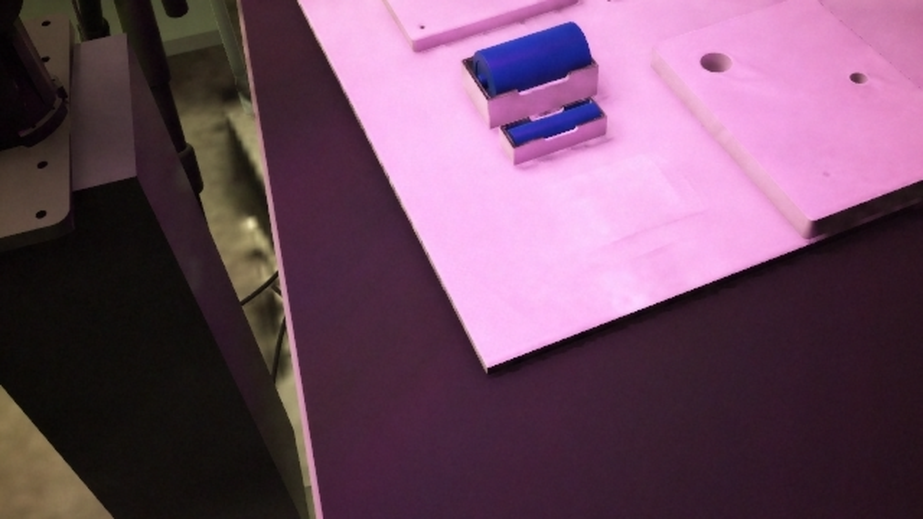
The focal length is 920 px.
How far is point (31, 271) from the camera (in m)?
0.545
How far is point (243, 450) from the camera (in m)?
0.748
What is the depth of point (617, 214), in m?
0.460
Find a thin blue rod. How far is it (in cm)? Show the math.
Pixel: (553, 126)
Endpoints: (510, 139), (599, 110)
Size in pixels = √((599 − 510)² + (139 − 110)²) = 94 px
Physical size ≈ 5.1 cm
Distance = focal length × physical size / size in pixels = 920 × 5.1 / 94 = 49.9 cm
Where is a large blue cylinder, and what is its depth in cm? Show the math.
Pixel: (532, 51)
Endpoints: (524, 36), (539, 84)
Size in pixels = √((539 − 524)² + (84 − 36)²) = 50 px
Physical size ≈ 2.9 cm
Distance = focal length × physical size / size in pixels = 920 × 2.9 / 50 = 53.4 cm
